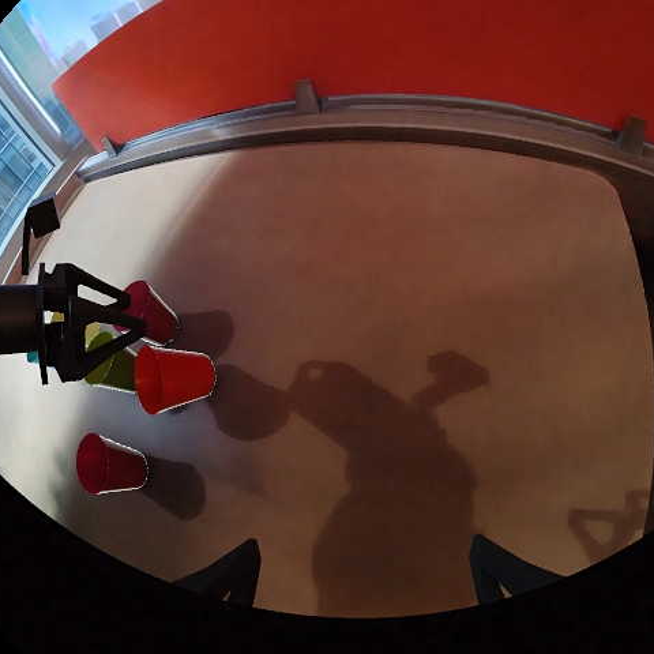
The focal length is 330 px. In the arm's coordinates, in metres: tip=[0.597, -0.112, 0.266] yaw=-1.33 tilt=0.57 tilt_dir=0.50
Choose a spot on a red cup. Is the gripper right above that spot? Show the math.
Red cup: pixel (181, 380)
Where the gripper would land: (395, 501)
Gap right in the picture: about -0.216 m
Gap up in the picture: about 0.113 m
Picture right, in the arm's axes = (cos(yaw), sin(yaw)) = (cos(-1.33), sin(-1.33)) = (0.238, -0.971)
Picture up, in the arm's axes = (-sin(yaw), cos(yaw)) = (0.971, 0.238)
Move = gap right * picture right + gap up * picture up = -0.216 * (0.238, -0.971) + 0.113 * (0.971, 0.238) = (0.058, 0.237) m
New position = tip + move = (0.597, -0.112) + (0.058, 0.237) = (0.655, 0.125) m
Distance to move = sqrt(0.058^2 + 0.237^2) = 0.244 m
Lined up (within 0.02 m)? 0.244 >= 0.02, so no
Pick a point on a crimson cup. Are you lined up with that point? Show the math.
Crimson cup: pixel (104, 466)
Where the gripper would land: (395, 501)
Gap right in the picture: about -0.378 m
Gap up in the picture: about -0.004 m
Picture right, in the arm's axes = (cos(yaw), sin(yaw)) = (cos(-1.33), sin(-1.33)) = (0.238, -0.971)
Picture up, in the arm's axes = (-sin(yaw), cos(yaw)) = (0.971, 0.238)
Move = gap right * picture right + gap up * picture up = -0.378 * (0.238, -0.971) + (-0.004) * (0.971, 0.238) = (-0.094, 0.366) m
New position = tip + move = (0.597, -0.112) + (-0.094, 0.366) = (0.503, 0.254) m
Distance to move = sqrt((-0.094)^2 + 0.366^2) = 0.378 m
Lined up (within 0.02 m)? 0.378 >= 0.02, so no
